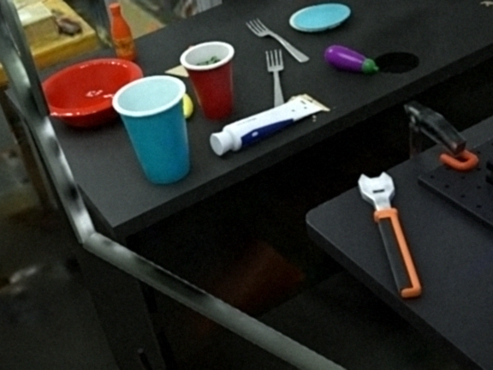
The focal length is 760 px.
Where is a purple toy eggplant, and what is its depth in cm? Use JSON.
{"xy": [340, 58], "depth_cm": 118.2}
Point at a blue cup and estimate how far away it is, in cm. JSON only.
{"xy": [156, 127], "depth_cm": 97.3}
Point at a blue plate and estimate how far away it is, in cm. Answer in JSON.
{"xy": [303, 20], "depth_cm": 135.3}
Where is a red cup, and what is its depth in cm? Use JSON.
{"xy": [217, 104], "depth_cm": 112.7}
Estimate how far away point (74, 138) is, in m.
1.18
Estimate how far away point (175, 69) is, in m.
1.30
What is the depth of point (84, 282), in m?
2.04
